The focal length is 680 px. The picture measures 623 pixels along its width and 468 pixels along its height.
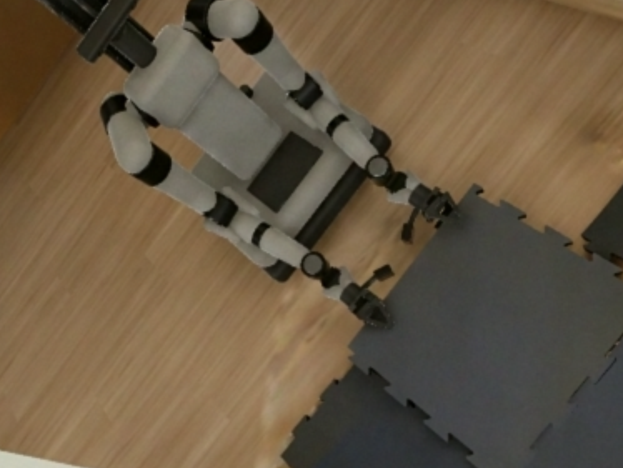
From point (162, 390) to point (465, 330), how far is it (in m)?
0.985

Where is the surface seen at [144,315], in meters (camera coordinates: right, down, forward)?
(-0.547, 0.270, 2.208)

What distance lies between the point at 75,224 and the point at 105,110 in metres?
1.171

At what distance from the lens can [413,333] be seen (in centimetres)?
153.3

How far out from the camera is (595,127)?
1605mm

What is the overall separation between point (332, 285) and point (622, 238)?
643 mm

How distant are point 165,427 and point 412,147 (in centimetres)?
105.8

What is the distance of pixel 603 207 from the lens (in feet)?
4.941

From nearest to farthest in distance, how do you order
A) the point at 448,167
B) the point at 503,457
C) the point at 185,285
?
the point at 503,457, the point at 448,167, the point at 185,285

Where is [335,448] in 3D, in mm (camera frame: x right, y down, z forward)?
(58, 515, 1582)

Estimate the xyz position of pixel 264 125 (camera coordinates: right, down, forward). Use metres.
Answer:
(-0.122, -0.270, 1.797)

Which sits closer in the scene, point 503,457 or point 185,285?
point 503,457

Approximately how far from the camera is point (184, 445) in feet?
6.144

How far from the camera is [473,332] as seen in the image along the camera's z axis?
1.474 meters

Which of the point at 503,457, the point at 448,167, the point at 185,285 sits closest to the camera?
the point at 503,457

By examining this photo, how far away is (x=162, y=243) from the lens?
231.1 centimetres

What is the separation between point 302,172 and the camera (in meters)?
1.788

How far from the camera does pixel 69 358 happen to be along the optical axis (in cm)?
233.4

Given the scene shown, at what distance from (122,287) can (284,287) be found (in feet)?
2.315

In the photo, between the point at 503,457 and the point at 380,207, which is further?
the point at 380,207

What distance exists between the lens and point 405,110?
1955 millimetres

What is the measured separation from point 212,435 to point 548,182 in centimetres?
108.4
